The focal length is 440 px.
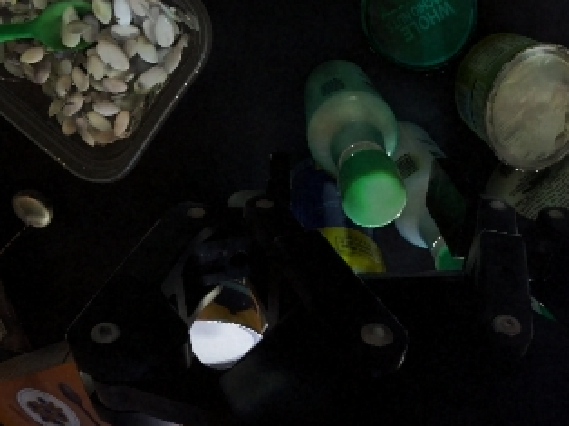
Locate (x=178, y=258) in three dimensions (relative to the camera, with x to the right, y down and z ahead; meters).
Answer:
(-0.024, 0.011, 0.101)

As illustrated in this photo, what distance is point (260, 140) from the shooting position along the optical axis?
0.328 meters

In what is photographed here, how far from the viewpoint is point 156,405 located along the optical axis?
0.257 feet

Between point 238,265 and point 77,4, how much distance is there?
221 mm

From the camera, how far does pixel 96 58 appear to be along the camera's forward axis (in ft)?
0.808

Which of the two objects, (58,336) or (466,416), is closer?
(466,416)

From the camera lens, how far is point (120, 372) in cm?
7.6

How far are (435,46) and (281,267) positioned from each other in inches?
9.75

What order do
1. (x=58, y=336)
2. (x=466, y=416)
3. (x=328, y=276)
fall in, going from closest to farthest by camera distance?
(x=466, y=416) < (x=328, y=276) < (x=58, y=336)

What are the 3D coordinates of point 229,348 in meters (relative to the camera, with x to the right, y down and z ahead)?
(-0.040, 0.101, 0.317)

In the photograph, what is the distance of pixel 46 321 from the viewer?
442 mm

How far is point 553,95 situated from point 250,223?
0.772ft

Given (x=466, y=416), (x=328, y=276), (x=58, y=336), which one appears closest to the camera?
(x=466, y=416)

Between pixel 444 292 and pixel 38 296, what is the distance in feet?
1.468

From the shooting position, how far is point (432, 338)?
8.4 cm

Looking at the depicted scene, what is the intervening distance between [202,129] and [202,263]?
0.221 m

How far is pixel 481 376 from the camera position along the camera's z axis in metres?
0.074

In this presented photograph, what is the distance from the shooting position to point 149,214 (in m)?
0.364

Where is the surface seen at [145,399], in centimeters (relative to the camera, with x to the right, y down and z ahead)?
(-2.6, 3.7, 7.8)

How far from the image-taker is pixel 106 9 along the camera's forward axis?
231 mm

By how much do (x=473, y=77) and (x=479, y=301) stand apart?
0.758 feet

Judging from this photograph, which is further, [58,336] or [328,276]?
[58,336]
